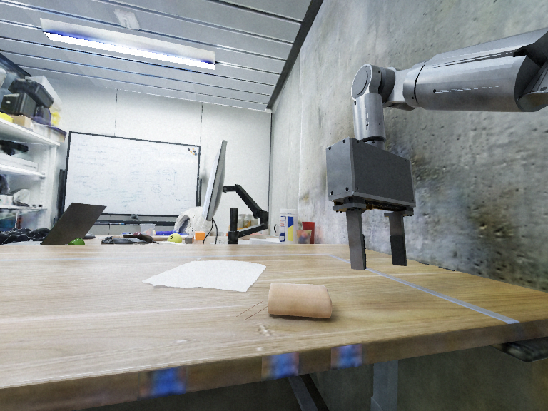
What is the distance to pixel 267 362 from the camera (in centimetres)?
19.9

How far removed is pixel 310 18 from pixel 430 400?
2149 millimetres

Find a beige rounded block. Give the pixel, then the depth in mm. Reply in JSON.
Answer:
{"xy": [280, 294], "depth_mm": 276}

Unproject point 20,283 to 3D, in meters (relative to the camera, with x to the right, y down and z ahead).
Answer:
(-0.426, 0.131, 0.363)

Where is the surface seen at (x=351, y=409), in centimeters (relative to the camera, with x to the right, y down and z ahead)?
(33.6, 88.8, 93.8)

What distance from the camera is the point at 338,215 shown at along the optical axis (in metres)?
1.127

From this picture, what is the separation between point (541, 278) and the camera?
1.347 feet

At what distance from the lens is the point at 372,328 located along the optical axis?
251 millimetres

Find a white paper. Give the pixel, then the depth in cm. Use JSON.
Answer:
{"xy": [238, 282], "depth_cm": 40.1}

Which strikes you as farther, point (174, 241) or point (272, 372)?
point (174, 241)

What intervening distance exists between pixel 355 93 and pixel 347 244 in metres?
0.781

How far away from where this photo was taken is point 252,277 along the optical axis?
431mm

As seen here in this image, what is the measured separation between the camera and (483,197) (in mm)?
509

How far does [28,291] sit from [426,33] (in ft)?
3.764

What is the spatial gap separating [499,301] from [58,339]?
0.594 meters

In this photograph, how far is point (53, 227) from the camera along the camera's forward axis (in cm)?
80.5

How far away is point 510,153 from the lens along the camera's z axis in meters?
0.466

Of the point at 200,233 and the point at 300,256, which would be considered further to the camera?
the point at 200,233

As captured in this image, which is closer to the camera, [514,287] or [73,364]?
[73,364]
